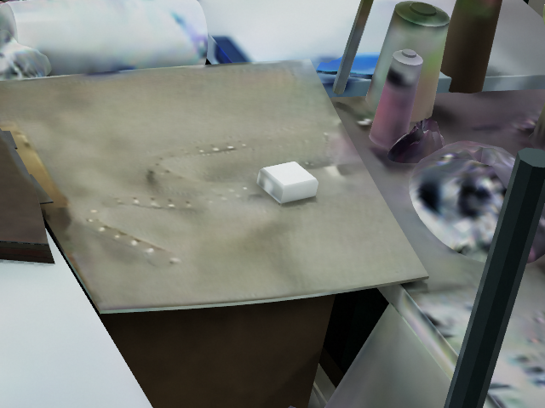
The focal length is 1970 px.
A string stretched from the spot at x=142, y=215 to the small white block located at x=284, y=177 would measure 0.19 m.
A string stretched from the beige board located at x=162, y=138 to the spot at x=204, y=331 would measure 0.31 m.
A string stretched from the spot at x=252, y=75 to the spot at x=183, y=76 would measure 0.10 m.
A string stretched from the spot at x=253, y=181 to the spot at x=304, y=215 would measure 0.08 m.
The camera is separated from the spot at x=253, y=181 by 2.32 m.
